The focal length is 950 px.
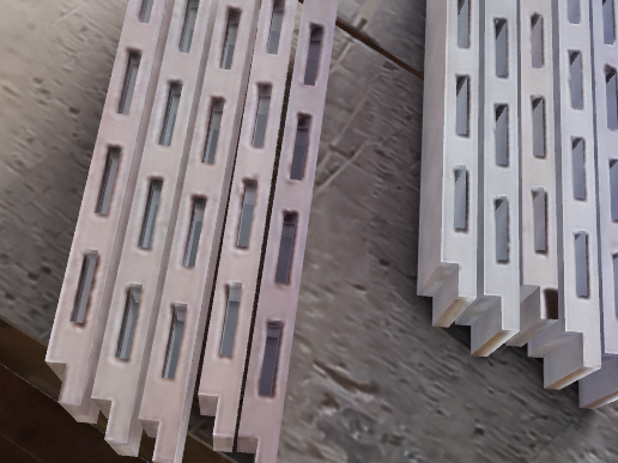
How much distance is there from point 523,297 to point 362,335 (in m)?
0.114

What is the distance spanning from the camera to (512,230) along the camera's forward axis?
603 mm

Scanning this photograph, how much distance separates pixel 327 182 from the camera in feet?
2.261

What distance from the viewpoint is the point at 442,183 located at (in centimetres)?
61.0

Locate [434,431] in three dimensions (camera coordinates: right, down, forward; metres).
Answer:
(0.084, 0.134, 0.638)

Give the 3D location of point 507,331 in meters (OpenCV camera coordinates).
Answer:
(0.124, 0.063, 0.586)

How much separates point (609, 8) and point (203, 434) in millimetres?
411

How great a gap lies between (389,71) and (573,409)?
0.285 metres

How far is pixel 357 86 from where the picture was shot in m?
0.716

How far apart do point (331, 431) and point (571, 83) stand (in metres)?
0.295

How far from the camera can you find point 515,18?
0.655 m

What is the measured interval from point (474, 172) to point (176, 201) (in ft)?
0.626

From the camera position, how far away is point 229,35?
2.188 ft

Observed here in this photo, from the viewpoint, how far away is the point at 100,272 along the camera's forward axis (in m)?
0.573

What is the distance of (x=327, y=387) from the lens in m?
0.642

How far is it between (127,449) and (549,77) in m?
0.363

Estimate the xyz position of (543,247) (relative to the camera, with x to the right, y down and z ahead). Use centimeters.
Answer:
(15.2, 1.0, 60.5)

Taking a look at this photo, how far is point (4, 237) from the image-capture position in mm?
657
